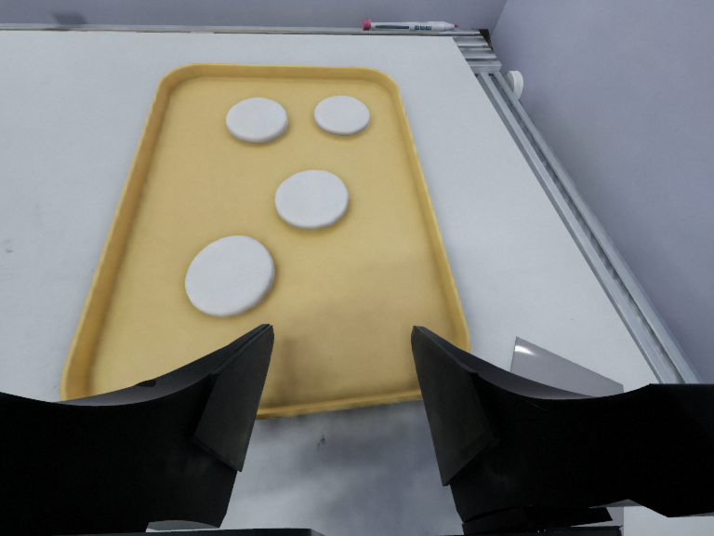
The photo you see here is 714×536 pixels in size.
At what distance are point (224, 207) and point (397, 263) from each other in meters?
0.14

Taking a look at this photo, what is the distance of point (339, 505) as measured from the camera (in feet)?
0.45

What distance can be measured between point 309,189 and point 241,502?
0.20m

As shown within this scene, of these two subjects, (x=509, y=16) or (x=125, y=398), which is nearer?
(x=125, y=398)

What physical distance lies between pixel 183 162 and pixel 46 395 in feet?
0.57

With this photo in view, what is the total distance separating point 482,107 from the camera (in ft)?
0.97

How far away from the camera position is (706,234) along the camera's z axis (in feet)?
0.69

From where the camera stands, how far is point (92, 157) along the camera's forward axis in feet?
0.72

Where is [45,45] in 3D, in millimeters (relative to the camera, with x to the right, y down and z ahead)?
(-321, -229, 278)

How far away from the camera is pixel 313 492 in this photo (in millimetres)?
139

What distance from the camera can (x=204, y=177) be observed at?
0.710ft

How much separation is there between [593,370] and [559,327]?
0.03 meters

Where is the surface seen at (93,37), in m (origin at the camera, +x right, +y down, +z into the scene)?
(-0.283, -0.247, 0.290)

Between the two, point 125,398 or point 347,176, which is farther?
point 347,176

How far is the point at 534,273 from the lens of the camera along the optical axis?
8.19 inches

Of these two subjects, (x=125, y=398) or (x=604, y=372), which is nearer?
(x=125, y=398)

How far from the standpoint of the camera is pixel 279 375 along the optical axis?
0.518 ft
